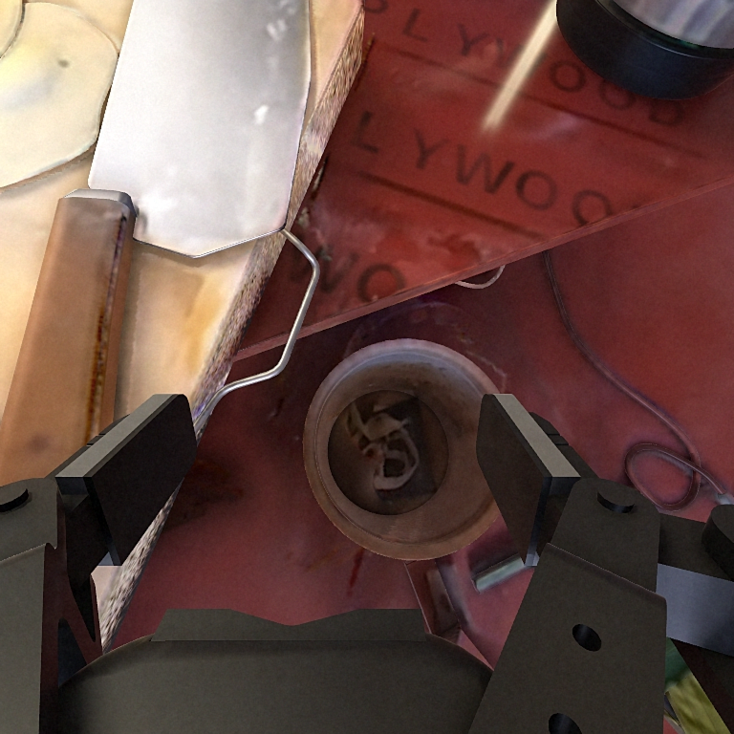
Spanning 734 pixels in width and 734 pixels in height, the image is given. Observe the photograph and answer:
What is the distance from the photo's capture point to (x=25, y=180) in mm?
169

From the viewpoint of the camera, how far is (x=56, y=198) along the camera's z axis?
0.168 metres

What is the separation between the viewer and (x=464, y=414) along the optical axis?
1.492 ft

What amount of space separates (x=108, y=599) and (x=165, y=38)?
0.258 metres

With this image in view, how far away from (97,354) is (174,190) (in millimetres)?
82

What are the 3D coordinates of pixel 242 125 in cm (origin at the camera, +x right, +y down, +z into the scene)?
(-6.1, -11.7, 18.1)

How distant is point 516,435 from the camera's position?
79mm

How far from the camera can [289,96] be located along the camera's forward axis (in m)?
0.188

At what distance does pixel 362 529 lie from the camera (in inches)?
14.00

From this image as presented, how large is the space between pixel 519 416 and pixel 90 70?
0.251 meters

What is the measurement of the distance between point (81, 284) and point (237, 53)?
0.146 m

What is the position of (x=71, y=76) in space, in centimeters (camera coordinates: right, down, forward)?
(-14.3, -14.1, 18.0)

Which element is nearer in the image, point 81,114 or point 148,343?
point 148,343

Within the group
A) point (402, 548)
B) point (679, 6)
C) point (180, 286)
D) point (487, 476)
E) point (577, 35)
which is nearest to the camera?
point (487, 476)

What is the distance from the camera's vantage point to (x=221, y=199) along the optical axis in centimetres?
16.9

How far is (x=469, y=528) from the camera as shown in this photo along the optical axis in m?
0.350

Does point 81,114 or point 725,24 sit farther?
point 725,24
